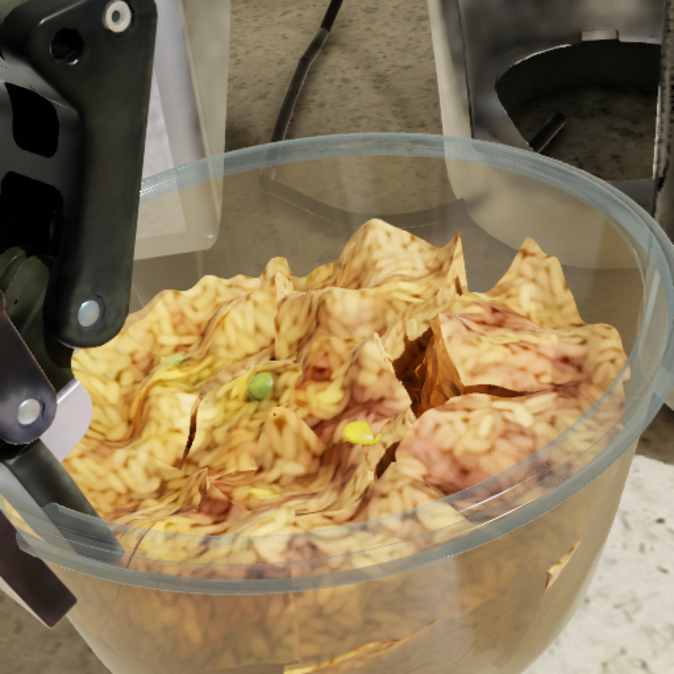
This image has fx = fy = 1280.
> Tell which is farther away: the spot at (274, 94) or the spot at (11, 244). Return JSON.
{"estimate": "spot at (274, 94)"}
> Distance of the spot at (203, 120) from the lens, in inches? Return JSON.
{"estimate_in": 16.4}
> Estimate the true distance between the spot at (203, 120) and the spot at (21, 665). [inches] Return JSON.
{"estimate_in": 7.1}
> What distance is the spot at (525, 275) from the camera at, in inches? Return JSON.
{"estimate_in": 11.9}
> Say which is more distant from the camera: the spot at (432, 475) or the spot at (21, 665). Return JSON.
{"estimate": "spot at (21, 665)"}
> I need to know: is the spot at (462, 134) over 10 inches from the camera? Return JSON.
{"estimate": true}
